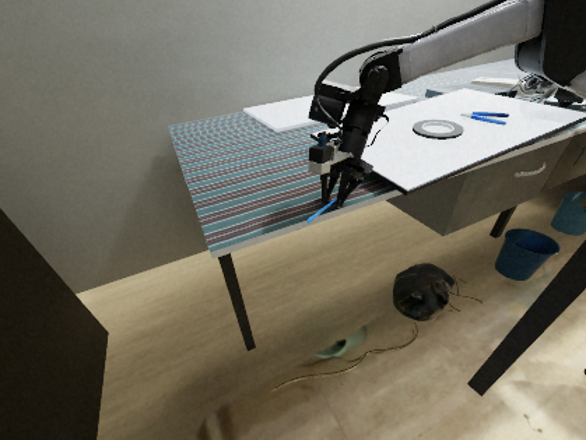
Verify: the tape roll near (418, 132) has smaller depth from the camera than the white panel near (279, 115). Write 1 for yes and 0 for no.
1

Give an estimate of the distance between the tape roll near (418, 132) and the white panel near (279, 115). I need it in m.
~0.637 meters

Estimate how far from the lens the blue bin near (513, 261) is. I need it in m.
~1.356 meters

Which has the larger distance to the camera, the black bag near (420, 301) or point (470, 38)?
the black bag near (420, 301)

Which one is less deep in the scene, point (234, 111) or point (168, 21)?
point (168, 21)

What distance is point (169, 113) from the camera at, in m?
~1.210 meters

